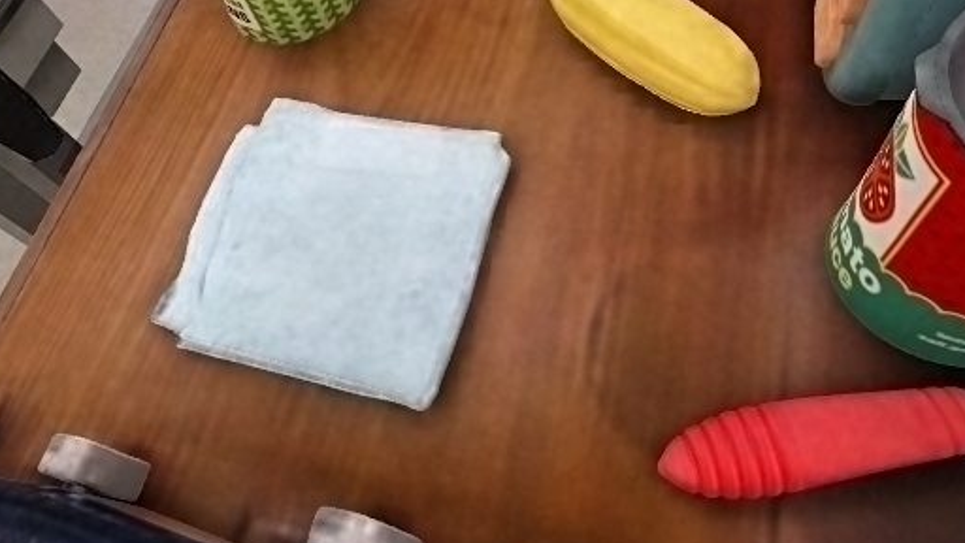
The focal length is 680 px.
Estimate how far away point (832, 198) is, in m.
0.213
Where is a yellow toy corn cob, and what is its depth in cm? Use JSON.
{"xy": [715, 61], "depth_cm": 21.7}
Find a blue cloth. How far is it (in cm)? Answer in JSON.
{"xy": [372, 268], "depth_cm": 23.0}
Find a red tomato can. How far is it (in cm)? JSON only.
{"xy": [909, 268], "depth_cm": 16.4}
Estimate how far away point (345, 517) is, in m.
0.164
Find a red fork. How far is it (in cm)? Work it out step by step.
Position in the image: (839, 425)
Edges: (841, 394), (856, 476)
Apparent size = √((856 − 841)² + (476 − 394)²) = 83 px
Actual size ≈ 2.0 cm
Depth = focal length × actual size / apparent size = 680 × 2.0 / 83 = 16.4 cm
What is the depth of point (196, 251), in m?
0.254
